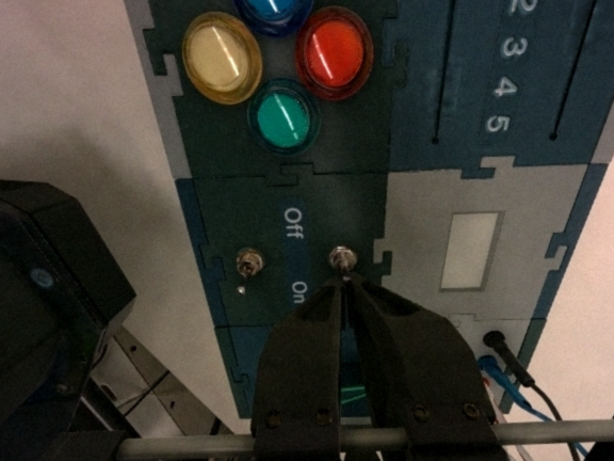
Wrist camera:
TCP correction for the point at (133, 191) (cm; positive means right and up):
(-17.2, 2.8)
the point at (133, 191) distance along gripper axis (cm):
9.7
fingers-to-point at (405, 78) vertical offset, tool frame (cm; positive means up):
10.1
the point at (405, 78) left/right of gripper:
right
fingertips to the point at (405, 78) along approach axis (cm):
1.1
